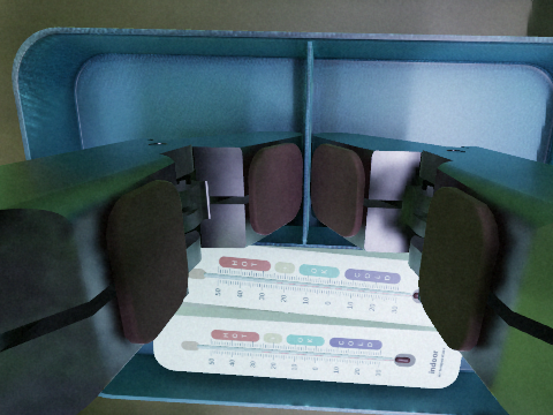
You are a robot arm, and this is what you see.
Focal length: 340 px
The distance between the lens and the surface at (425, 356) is 0.15 m.
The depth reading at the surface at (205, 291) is 0.15 m.
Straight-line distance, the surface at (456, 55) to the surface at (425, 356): 0.13 m.
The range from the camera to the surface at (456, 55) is 0.12 m.
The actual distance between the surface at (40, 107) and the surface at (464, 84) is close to 0.17 m.
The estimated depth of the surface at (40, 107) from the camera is 0.14 m.
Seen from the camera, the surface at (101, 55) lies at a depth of 0.15 m.
